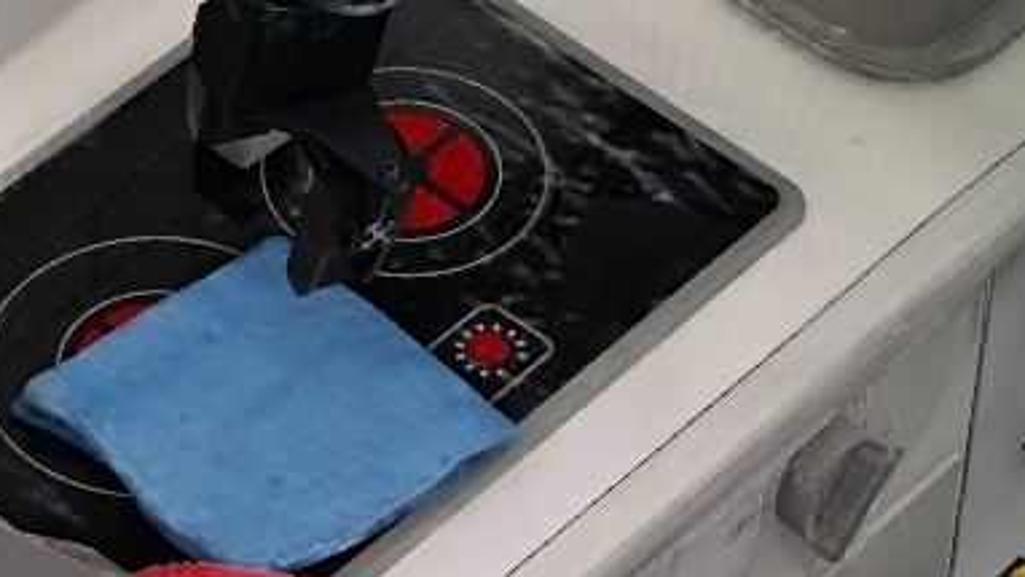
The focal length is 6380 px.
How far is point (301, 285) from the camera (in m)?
1.863
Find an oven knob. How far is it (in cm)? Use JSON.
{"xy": [825, 470], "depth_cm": 200.1}
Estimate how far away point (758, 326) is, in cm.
198.2
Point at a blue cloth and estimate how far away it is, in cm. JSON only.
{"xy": [197, 387], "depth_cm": 195.0}
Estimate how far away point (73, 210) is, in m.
2.009
